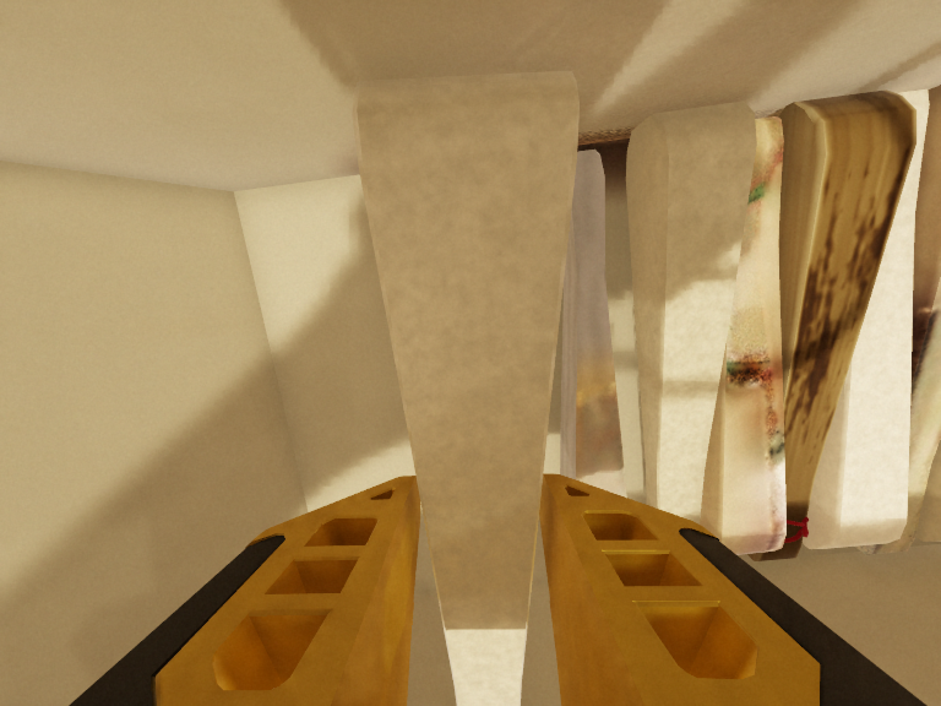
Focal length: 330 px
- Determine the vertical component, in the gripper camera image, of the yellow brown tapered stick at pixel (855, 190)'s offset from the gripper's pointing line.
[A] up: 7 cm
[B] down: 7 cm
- A
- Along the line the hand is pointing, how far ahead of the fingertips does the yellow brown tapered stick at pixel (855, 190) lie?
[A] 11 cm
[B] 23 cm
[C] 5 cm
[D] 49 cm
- C
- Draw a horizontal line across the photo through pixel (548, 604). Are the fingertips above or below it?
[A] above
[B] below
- A
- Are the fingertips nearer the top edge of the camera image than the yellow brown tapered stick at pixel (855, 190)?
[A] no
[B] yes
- A
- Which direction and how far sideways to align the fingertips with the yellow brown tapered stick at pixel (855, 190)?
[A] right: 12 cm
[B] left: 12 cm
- A
